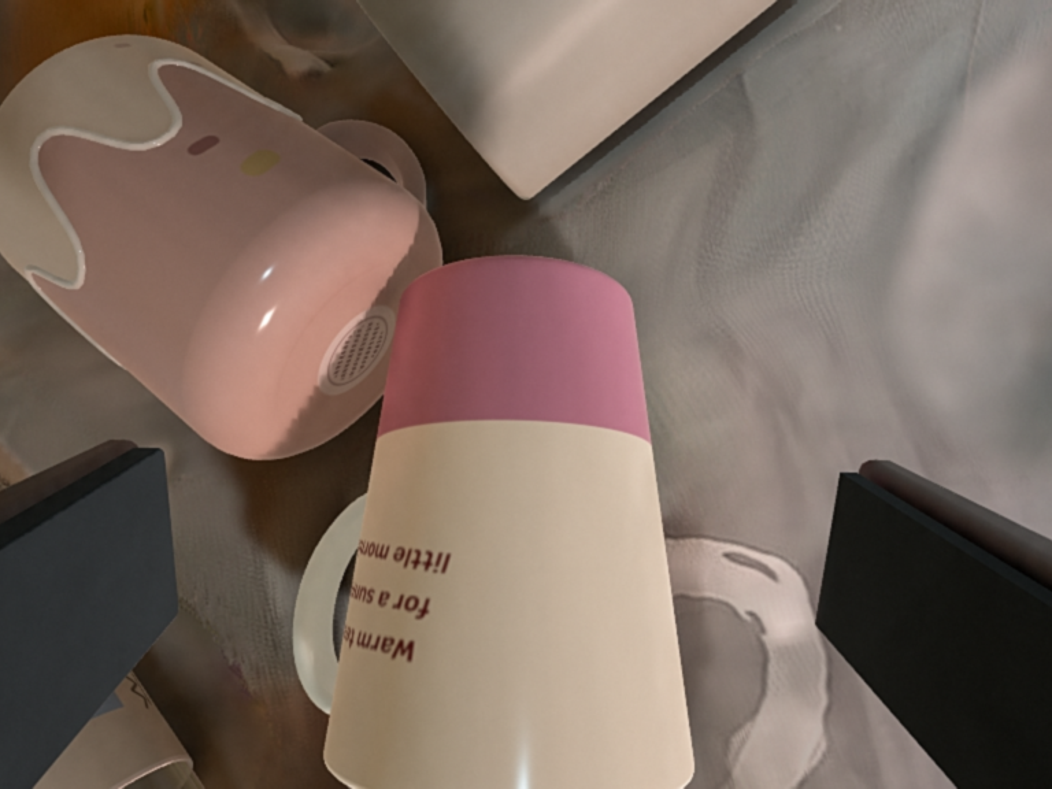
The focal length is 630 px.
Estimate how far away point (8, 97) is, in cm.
14.9
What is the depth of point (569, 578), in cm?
11.7
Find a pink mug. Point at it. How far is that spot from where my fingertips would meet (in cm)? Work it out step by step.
Where the fingertips would meet: pixel (500, 540), depth ≈ 7.6 cm
Pink mug: pixel (263, 347), depth ≈ 13.3 cm
Ahead = object depth − fingertip depth = 13.3 − 7.6 = 5.7 cm
Right of the fingertips ≈ -4.9 cm
Down from the fingertips ≈ -2.8 cm
Distance = √(ahead² + right² + down²) = √(5.7² + (-4.9)² + (-2.8)²) = 8.0 cm
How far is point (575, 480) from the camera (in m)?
0.125
